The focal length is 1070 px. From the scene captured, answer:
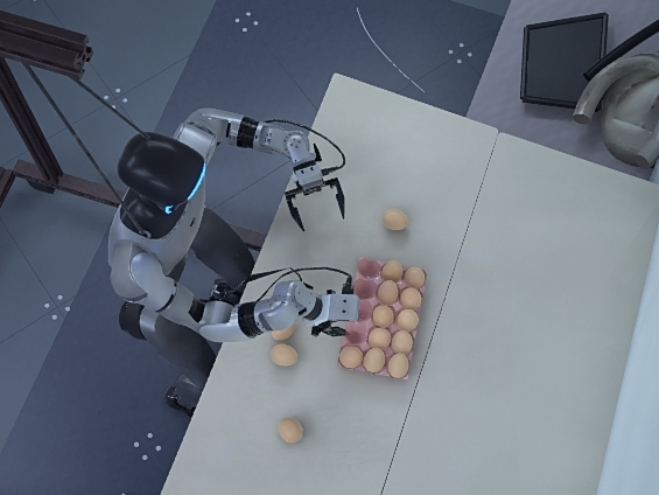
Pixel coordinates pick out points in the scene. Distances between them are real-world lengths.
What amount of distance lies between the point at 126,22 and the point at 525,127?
139.3 centimetres

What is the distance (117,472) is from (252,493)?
87.9cm

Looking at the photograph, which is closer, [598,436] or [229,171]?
[598,436]

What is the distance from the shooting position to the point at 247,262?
252.6cm

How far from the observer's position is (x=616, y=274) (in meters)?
2.24

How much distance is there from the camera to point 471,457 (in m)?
2.10

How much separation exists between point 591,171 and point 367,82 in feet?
3.63

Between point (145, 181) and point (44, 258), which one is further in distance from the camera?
point (44, 258)

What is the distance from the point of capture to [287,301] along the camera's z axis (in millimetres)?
1941

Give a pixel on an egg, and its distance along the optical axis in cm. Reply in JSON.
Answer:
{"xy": [277, 354], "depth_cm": 213.5}

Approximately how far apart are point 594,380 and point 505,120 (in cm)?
76.1

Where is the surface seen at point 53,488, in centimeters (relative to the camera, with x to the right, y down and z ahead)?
(-72.4, 63.1, 282.5)

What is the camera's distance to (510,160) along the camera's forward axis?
2.34 meters

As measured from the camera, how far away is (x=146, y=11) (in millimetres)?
3378

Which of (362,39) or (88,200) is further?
(362,39)

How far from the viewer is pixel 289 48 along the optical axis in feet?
10.92

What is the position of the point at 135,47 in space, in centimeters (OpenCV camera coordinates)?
(-60.1, -62.1, 332.8)

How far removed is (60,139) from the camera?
3207mm
